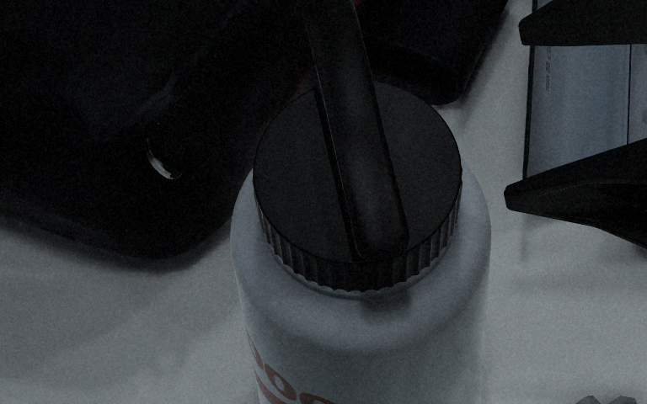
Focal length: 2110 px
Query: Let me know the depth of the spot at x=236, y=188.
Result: 902 mm
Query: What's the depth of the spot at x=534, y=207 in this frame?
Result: 642 mm
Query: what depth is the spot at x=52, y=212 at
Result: 884 mm
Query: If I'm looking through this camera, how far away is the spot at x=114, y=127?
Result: 834 mm
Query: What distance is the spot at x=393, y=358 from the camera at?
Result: 719 mm
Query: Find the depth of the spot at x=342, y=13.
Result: 670 mm
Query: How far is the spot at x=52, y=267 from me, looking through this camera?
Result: 945 mm
